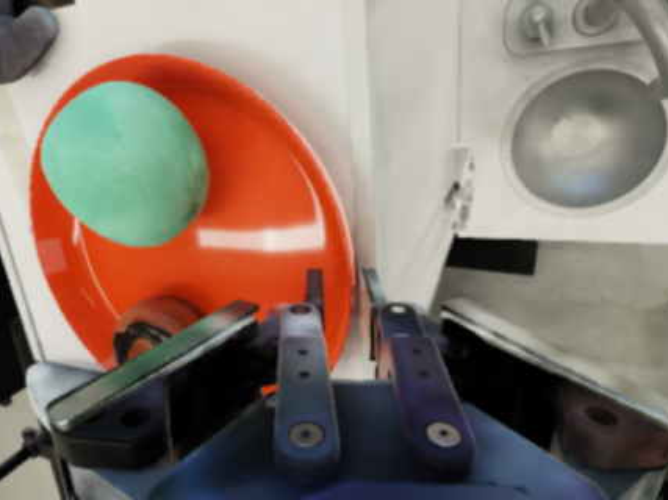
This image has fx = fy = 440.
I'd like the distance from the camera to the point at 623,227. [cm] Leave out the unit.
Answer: 48.9
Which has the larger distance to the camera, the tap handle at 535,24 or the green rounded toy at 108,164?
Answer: tap handle
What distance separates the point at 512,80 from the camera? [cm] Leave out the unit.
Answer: 47.9
